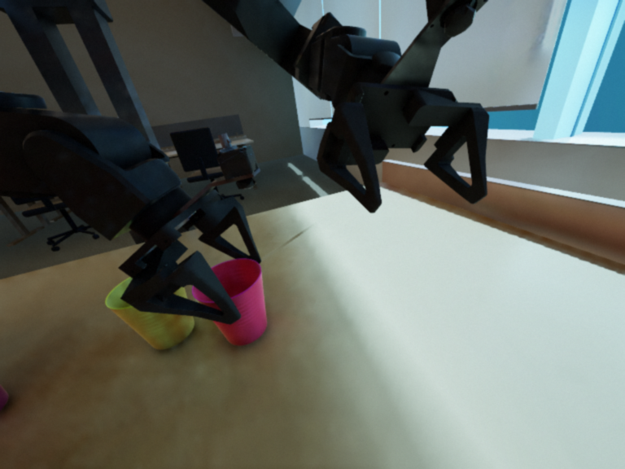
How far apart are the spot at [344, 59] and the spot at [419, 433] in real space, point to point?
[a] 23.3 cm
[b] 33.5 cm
[b]
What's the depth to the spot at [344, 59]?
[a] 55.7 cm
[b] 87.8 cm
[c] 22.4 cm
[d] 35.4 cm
[c]
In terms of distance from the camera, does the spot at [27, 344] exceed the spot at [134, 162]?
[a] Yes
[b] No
[a]
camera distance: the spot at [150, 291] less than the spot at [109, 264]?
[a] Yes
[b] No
[a]
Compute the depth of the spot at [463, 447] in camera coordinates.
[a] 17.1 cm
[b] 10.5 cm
[a]
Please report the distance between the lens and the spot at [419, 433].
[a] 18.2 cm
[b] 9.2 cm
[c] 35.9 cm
[a]
